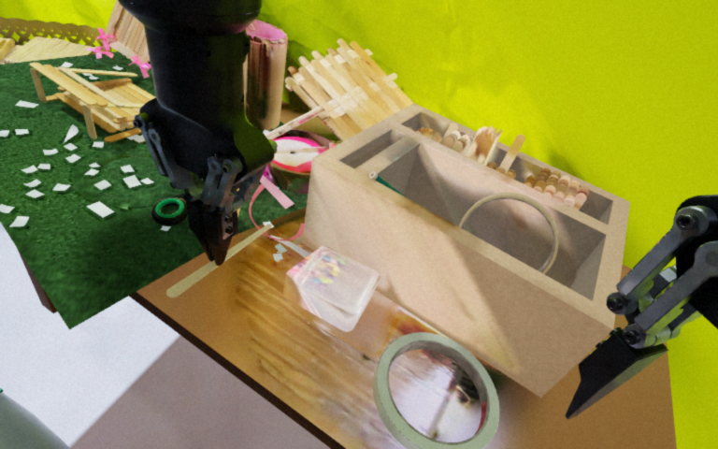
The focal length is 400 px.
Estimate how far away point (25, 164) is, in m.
0.386
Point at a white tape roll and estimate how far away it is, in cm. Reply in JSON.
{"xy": [391, 415], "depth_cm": 27.9}
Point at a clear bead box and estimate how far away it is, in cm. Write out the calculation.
Location: (338, 296)
Endpoints: (296, 264), (367, 305)
Apparent size = √((367 − 296)² + (305 − 264)²) = 82 px
Physical size ≈ 6.9 cm
Depth = focal length × physical size ÷ apparent size = 400 × 6.9 ÷ 82 = 33.7 cm
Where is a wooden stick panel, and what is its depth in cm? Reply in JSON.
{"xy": [343, 91], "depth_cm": 49.7}
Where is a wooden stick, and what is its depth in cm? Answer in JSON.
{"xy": [198, 273], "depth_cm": 31.2}
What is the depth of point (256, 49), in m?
0.459
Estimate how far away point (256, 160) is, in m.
0.237
